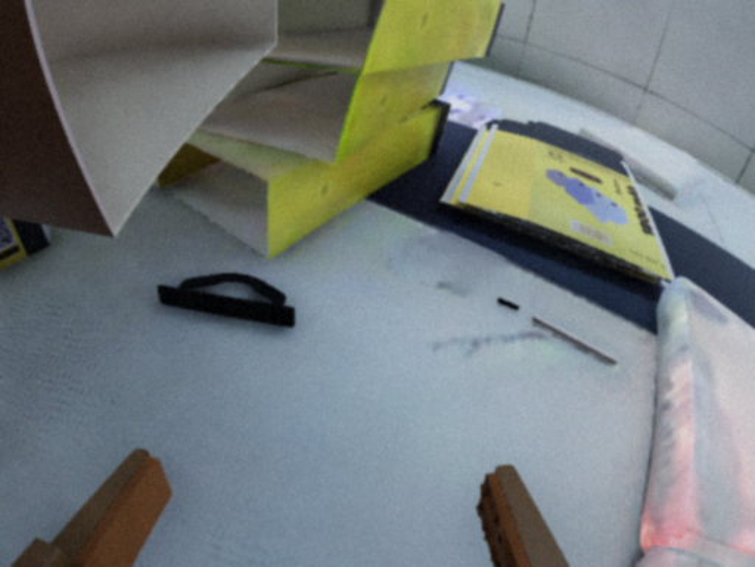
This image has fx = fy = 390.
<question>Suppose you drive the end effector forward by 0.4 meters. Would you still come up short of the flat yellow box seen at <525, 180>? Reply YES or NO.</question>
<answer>NO</answer>
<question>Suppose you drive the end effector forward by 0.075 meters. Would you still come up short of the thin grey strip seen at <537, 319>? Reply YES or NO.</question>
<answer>YES</answer>
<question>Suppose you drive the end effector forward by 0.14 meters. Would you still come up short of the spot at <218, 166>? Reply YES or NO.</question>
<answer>YES</answer>
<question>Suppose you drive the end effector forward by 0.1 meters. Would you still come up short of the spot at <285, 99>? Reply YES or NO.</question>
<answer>YES</answer>
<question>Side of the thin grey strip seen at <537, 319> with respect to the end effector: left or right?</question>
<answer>right</answer>
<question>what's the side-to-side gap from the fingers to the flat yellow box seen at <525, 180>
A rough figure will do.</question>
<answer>0.12 meters to the right</answer>
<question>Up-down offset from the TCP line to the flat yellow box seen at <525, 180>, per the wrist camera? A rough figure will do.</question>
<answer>0.07 meters up</answer>
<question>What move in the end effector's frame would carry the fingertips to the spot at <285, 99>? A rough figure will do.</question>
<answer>0.05 meters to the left, 0.12 meters up and 0.20 meters forward</answer>
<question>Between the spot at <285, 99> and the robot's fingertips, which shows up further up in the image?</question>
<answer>the spot at <285, 99></answer>
